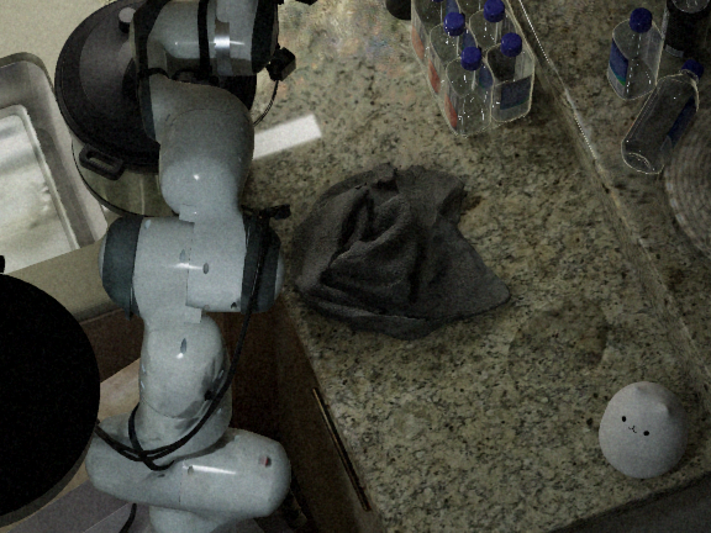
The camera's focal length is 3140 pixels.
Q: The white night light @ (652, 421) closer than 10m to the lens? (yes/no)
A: Yes.
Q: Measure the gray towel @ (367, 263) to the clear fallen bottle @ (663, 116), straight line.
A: 0.46m.
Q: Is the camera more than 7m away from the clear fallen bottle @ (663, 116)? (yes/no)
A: No.
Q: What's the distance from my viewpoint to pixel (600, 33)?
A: 4.53m.
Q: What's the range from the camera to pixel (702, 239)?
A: 4.37m.
